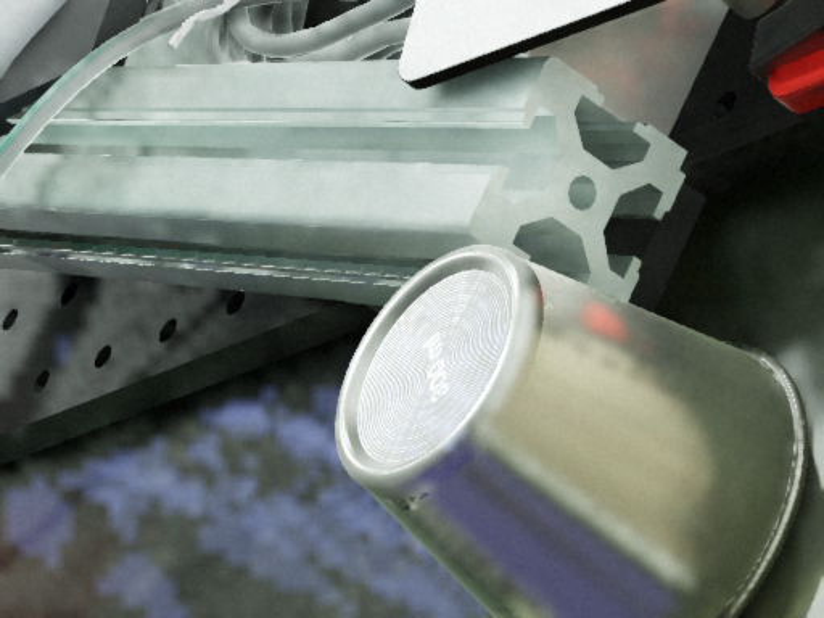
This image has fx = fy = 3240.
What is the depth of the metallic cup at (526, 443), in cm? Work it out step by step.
Real size ≈ 8.4 cm
Opposite edges: (346, 373), (783, 544)
Size in pixels = √((783 − 346)² + (544 − 373)²) = 469 px
Distance = focal length × real size ÷ size in pixels = 3240 × 8.4 ÷ 469 = 58.0 cm
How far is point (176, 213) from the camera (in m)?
0.699
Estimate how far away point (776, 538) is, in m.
0.566
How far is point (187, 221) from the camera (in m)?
0.698
